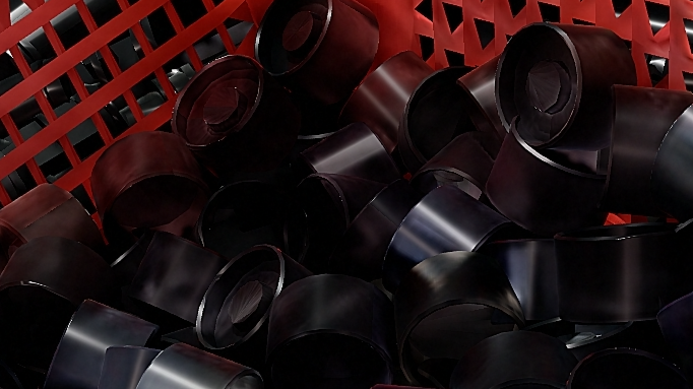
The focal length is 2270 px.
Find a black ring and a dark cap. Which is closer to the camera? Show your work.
Black ring: pixel (351, 325), depth ≈ 42.7 cm
Dark cap: pixel (309, 17), depth ≈ 51.1 cm
Depths: 42.7 < 51.1
Answer: black ring
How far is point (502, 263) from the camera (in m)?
0.436
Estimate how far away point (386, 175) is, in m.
0.492
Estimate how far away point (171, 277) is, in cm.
47.5
